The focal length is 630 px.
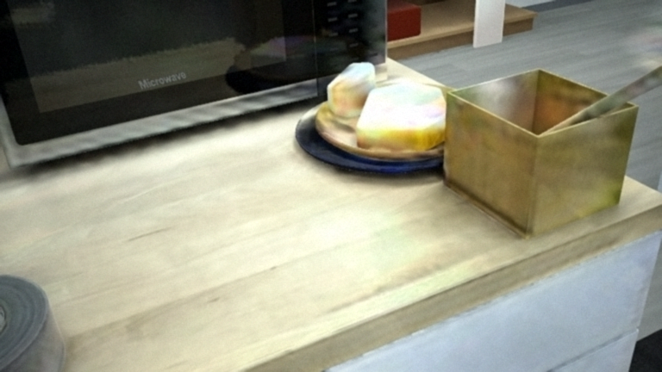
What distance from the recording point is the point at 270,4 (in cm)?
82.0

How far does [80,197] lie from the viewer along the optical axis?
73.2 cm

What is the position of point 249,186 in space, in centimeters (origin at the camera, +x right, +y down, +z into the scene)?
(-9.4, 0.1, 73.5)

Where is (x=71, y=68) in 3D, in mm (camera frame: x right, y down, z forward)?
(-302, -137, 739)

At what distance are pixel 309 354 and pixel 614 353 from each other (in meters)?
0.428

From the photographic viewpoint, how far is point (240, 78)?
0.844m

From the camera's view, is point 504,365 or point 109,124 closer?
point 504,365

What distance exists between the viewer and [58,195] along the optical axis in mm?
740

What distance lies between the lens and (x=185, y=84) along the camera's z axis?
81.2 cm

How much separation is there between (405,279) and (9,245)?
1.330 feet

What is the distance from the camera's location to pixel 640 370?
160.6 cm

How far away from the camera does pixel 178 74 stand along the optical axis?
80.1 centimetres

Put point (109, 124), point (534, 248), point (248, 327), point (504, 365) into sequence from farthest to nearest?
1. point (109, 124)
2. point (504, 365)
3. point (534, 248)
4. point (248, 327)

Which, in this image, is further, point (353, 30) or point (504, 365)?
point (353, 30)

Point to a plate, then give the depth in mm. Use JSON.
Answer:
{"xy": [334, 125], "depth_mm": 823}

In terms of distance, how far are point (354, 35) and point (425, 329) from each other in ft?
1.566

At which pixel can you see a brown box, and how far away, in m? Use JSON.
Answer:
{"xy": [597, 150], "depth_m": 0.606}

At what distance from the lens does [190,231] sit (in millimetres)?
658

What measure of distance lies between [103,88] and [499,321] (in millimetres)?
525
